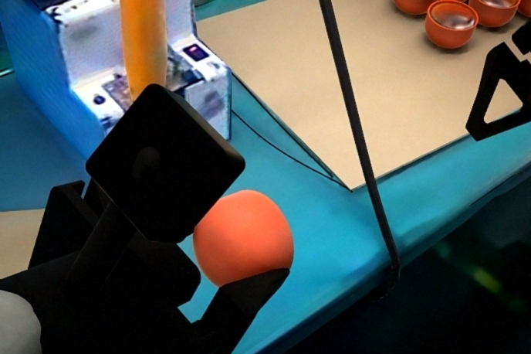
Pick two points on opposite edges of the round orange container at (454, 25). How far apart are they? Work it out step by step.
True span: about 5.4 cm
Edge pixels: (426, 18), (474, 30)
Span in pixels = sqrt((474 - 426)^2 + (30 - 18)^2) = 49 px
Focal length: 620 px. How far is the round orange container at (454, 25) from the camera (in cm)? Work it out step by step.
Distance from the camera = focal length * true span / span in pixels = 620 * 5.4 / 49 = 68.3 cm
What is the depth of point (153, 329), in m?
0.259
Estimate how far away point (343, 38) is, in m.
0.703
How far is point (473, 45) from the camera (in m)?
0.715
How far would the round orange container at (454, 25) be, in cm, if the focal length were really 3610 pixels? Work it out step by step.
Distance from the camera = focal length * true span / span in pixels = 3610 * 5.4 / 49 = 397.8 cm
